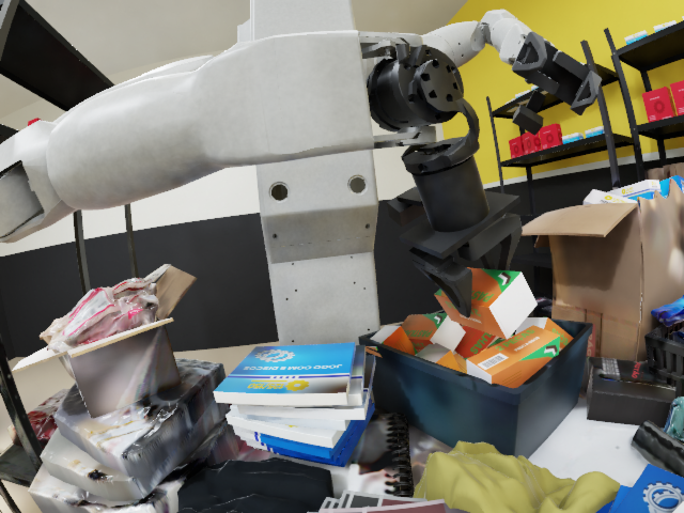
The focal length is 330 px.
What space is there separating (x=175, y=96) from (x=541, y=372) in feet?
1.315

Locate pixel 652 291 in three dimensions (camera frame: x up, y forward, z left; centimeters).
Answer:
(-5.2, 33.0, -46.4)

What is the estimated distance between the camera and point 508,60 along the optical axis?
1.578ft

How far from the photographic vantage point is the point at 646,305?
33.0cm

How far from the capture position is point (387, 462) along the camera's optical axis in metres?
0.313

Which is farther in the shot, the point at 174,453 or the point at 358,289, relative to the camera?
the point at 358,289

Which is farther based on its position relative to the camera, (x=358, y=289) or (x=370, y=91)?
(x=358, y=289)

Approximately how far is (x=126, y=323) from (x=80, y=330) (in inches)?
2.16

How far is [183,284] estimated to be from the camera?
0.361 meters

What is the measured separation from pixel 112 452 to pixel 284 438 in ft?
0.571

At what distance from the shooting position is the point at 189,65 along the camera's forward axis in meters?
0.473

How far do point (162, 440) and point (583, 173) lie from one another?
2206mm

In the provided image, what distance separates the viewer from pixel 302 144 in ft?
0.679

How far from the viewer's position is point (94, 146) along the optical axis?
0.188m

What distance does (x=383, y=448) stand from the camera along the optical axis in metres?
0.340

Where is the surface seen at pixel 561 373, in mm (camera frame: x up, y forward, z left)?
(-138, 307, -258)

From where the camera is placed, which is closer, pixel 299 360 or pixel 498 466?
pixel 498 466
